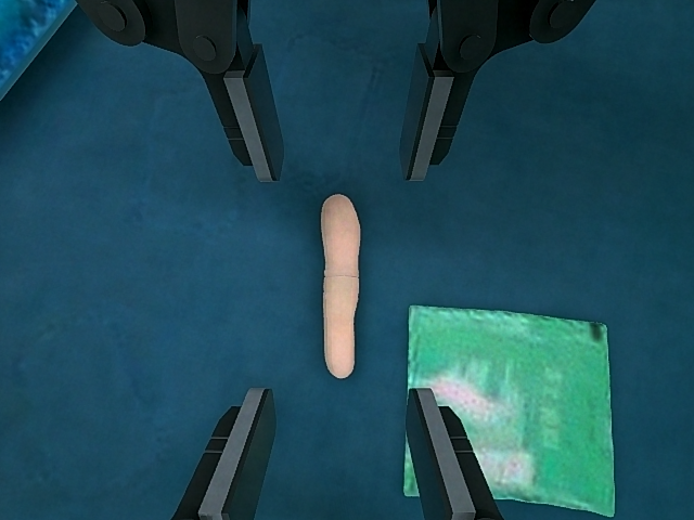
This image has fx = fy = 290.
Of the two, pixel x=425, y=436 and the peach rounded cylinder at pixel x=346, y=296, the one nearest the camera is pixel x=425, y=436.
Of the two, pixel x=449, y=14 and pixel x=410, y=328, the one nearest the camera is pixel x=449, y=14.
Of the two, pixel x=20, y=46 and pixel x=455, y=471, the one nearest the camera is pixel x=455, y=471.
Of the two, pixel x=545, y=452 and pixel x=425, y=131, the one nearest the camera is pixel x=425, y=131.
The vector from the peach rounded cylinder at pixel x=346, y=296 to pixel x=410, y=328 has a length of 0.04 m.
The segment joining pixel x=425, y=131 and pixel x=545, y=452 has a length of 0.15 m.
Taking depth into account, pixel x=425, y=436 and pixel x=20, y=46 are 0.26 m apart.
